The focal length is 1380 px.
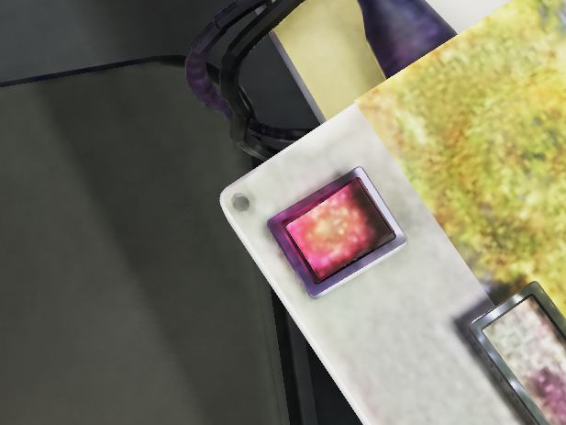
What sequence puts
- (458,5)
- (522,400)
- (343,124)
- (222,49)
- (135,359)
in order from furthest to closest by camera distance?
(222,49) → (135,359) → (458,5) → (343,124) → (522,400)

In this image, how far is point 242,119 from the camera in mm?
536

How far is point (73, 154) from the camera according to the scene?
1.024 metres

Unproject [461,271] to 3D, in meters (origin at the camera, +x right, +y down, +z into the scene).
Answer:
(0.050, 0.016, 0.387)

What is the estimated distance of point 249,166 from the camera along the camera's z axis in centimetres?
101.2

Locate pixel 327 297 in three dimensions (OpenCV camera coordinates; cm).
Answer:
(1.2, 2.4, 38.9)

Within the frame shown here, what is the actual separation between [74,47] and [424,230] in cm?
103.7

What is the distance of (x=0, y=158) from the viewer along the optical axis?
3.373 ft

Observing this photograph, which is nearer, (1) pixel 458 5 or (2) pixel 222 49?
(1) pixel 458 5

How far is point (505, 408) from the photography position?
1.240ft

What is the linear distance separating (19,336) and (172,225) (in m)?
0.136

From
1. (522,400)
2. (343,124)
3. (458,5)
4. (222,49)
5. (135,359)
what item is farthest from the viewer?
(222,49)

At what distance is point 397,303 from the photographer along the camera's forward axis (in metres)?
0.387

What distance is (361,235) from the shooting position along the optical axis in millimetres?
386

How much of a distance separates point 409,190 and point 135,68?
26.30 inches

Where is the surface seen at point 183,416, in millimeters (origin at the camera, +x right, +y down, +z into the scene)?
(-70, 143, 974)

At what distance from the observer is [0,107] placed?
1.037 metres

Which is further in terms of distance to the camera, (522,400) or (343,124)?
(343,124)

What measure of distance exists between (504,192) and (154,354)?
62.8 centimetres

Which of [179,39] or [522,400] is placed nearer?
[522,400]

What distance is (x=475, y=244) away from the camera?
0.388 m

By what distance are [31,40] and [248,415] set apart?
0.572m

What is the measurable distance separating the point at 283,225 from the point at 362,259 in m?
0.025
